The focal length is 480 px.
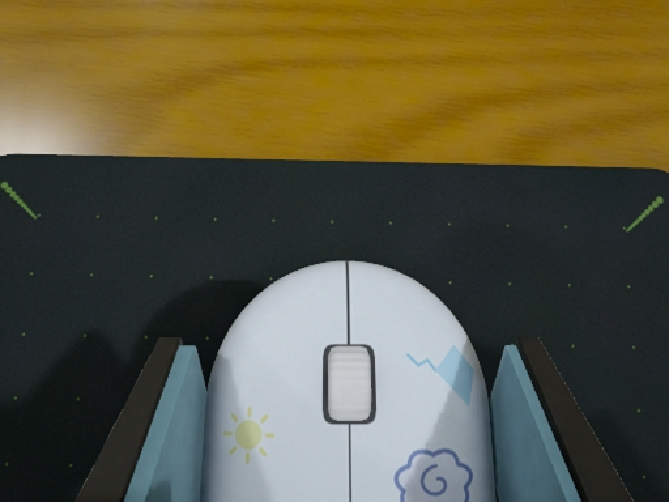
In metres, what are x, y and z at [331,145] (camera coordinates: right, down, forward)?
(-0.001, -0.037, 0.171)

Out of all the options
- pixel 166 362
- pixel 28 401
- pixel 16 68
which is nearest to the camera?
pixel 166 362

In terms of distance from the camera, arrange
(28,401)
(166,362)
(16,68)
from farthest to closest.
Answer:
(16,68) > (28,401) > (166,362)

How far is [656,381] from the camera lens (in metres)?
0.156

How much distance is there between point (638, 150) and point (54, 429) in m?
0.219

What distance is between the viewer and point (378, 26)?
179mm

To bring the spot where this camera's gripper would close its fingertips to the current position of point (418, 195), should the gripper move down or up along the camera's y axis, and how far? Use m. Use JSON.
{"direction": "up", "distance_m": 0.049}

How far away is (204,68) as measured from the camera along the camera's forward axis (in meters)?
0.176

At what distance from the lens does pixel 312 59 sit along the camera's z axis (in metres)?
0.177

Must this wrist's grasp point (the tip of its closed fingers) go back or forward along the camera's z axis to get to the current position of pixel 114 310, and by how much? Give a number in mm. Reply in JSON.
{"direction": "forward", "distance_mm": 58}

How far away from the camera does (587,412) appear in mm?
154

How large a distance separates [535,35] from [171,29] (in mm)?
135

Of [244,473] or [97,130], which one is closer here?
[244,473]

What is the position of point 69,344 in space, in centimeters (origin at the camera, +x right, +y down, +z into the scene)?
(-8.6, 3.0, 15.7)

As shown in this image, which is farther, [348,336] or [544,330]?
[544,330]

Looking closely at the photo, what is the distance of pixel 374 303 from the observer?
0.332ft

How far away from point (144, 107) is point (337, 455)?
14.0cm

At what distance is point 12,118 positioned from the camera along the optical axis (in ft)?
0.565

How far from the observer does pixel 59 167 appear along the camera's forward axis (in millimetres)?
167

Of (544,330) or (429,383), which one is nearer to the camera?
(429,383)

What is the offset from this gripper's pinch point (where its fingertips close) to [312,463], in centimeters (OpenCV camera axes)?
(-0.7, 1.1, -1.1)

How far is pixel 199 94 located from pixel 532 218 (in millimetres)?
126

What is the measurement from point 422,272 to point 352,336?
0.228 ft

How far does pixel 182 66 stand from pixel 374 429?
0.146 meters

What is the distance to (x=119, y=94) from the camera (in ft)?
0.571

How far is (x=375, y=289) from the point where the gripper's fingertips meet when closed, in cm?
2.2

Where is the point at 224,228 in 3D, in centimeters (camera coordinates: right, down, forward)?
(-3.8, -0.8, 16.4)
